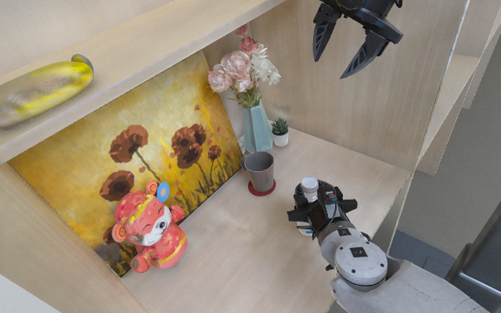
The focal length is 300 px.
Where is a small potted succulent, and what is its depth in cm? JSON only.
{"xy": [281, 134], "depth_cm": 101.8}
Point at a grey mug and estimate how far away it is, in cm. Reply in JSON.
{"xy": [256, 160], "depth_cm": 91.4}
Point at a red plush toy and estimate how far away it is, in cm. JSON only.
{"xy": [148, 233], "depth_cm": 67.8}
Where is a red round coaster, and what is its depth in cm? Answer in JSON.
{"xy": [261, 194], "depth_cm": 90.8}
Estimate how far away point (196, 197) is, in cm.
89.7
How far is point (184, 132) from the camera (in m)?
0.815
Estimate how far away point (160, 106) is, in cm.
74.7
